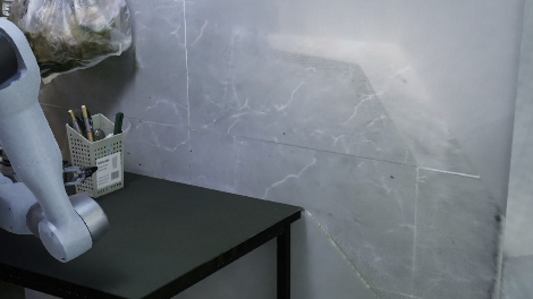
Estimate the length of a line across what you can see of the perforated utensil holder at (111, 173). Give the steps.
Real size ≈ 12.7 cm
Edges: (71, 161), (123, 154)
Size in the image = √((123 - 71)² + (161 - 154)²) = 52 px
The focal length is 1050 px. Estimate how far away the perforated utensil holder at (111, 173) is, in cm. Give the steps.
Depth = focal length · real size / size in the image = 1050 · 12.7 / 52 = 256.4 cm
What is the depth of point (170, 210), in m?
2.36
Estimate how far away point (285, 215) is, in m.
2.32
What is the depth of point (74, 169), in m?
2.32
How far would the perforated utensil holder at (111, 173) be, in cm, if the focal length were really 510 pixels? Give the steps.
Depth = focal length · real size / size in the image = 510 · 12.7 / 52 = 124.6 cm
